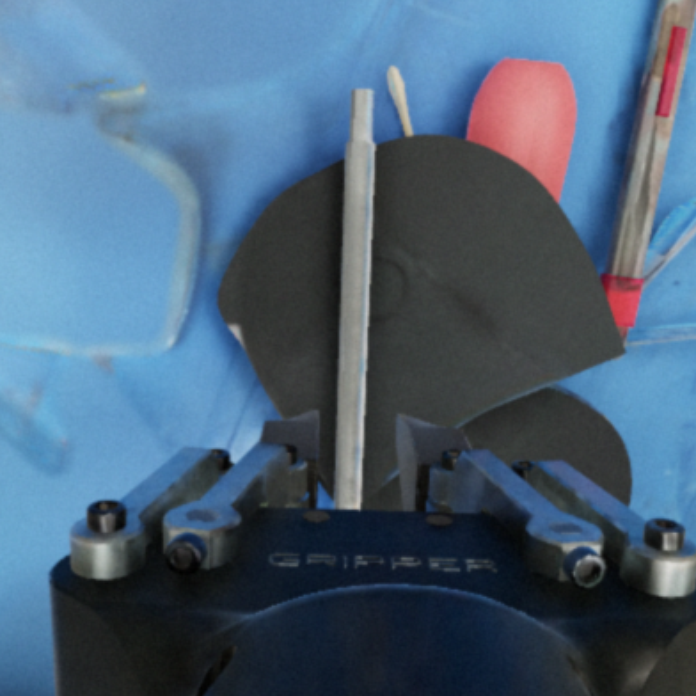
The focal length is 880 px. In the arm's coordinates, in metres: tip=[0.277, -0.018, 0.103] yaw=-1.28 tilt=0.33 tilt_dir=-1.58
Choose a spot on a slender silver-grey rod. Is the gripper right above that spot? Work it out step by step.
Slender silver-grey rod: at (355, 334)
Where the gripper would land: (325, 384)
Error right in the image ≈ 0.006 m
Error up in the image ≈ 0.018 m
Image right, in the arm's axes = (cos(yaw), sin(yaw)) = (cos(-1.28), sin(-1.28)) = (0.287, -0.958)
Image up, in the arm's axes = (-sin(yaw), cos(yaw)) = (0.958, 0.287)
Move = error right × image right + error up × image up = 0.006 × (0.287, -0.958) + 0.018 × (0.958, 0.287) = (0.019, -0.001) m
Target = tip + move = (0.277, -0.018) + (0.019, -0.001) = (0.296, -0.019) m
Length of the move = √(0.019² + (-0.001)²) = 0.019 m
Lined up (within 0.02 m)? 0.019 < 0.02, so yes
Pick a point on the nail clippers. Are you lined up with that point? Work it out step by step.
Nail clippers: at (675, 235)
Where the gripper would land: (325, 384)
Error right in the image ≈ 0.124 m
Error up in the image ≈ 0.041 m
Image right, in the arm's axes = (cos(yaw), sin(yaw)) = (cos(-1.28), sin(-1.28)) = (0.287, -0.958)
Image up, in the arm's axes = (-sin(yaw), cos(yaw)) = (0.958, 0.287)
Move = error right × image right + error up × image up = 0.124 × (0.287, -0.958) + 0.041 × (0.958, 0.287) = (0.075, -0.107) m
Target = tip + move = (0.277, -0.018) + (0.075, -0.107) = (0.352, -0.125) m
Length of the move = √(0.075² + (-0.107)²) = 0.131 m
Lined up (within 0.02 m)? 0.131 ≥ 0.02, so no
